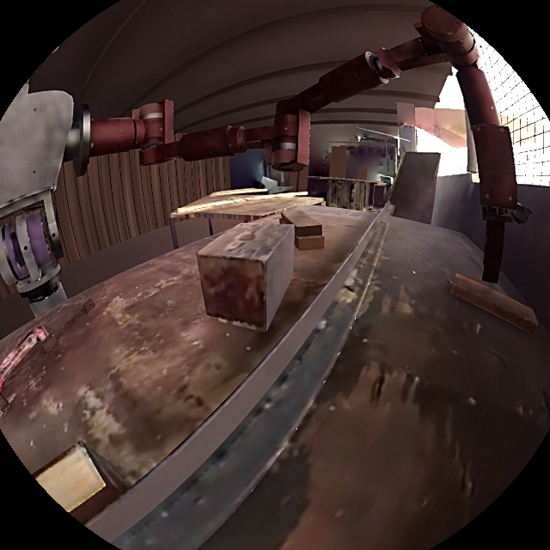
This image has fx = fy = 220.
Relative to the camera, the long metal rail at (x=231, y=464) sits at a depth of 0.086 meters.
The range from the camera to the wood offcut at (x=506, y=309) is 0.162 meters.
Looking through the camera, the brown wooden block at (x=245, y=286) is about 0.180 meters away.
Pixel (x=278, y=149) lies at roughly 0.371 meters from the camera.
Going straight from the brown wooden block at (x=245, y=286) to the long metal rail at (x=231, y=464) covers 0.134 meters.
